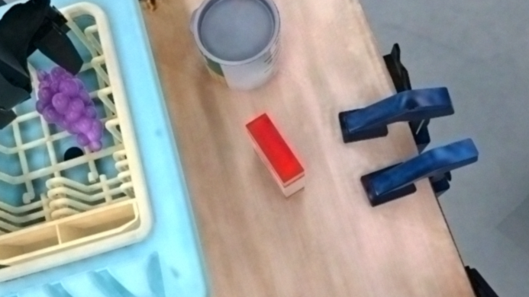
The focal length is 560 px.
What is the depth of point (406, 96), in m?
0.386
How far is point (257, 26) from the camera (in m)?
0.422
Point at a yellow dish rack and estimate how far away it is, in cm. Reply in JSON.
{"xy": [53, 237], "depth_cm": 41.4}
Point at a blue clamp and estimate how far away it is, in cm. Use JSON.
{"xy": [376, 115], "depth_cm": 40.3}
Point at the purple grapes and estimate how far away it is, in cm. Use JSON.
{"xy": [75, 103], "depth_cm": 41.0}
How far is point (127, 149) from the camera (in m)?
0.373
